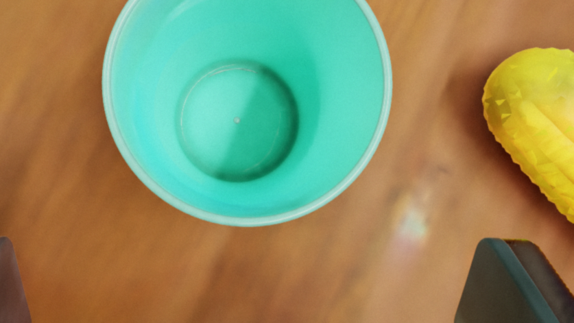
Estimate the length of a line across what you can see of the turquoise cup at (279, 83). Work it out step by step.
True size ≈ 5.0 cm
Edge pixels: (102, 83), (392, 83)
Size in pixels = 392 - 102 = 290 px
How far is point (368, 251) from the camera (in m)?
0.155
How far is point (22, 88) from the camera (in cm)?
15.9
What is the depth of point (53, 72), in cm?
15.9
